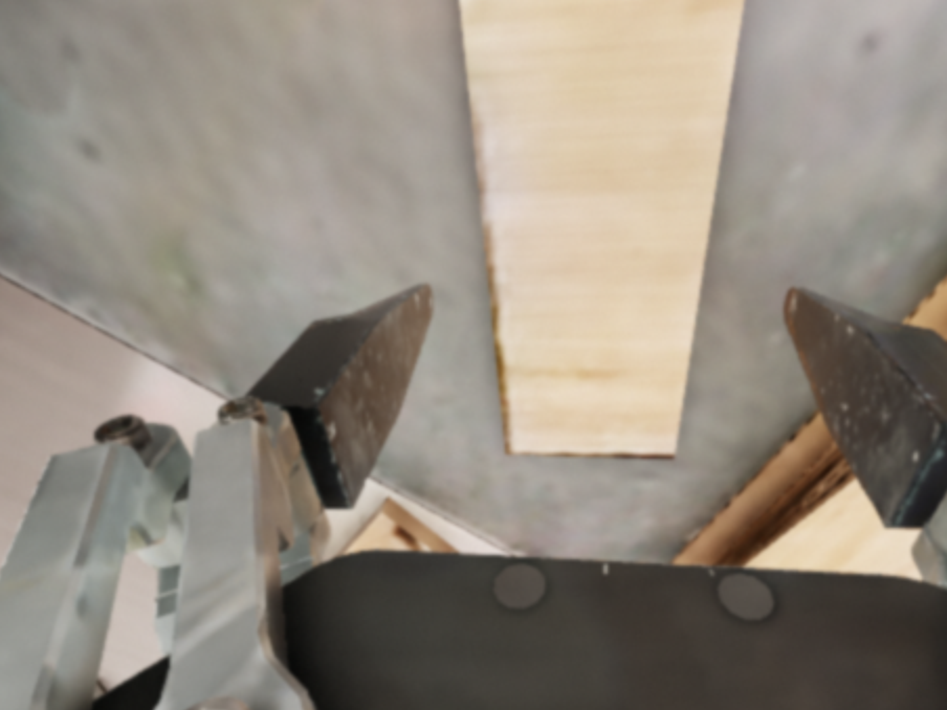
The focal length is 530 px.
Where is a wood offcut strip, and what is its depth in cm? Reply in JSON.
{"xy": [593, 252], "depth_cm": 15.1}
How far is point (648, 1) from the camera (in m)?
0.12
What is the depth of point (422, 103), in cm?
13.5
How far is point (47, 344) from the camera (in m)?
0.18
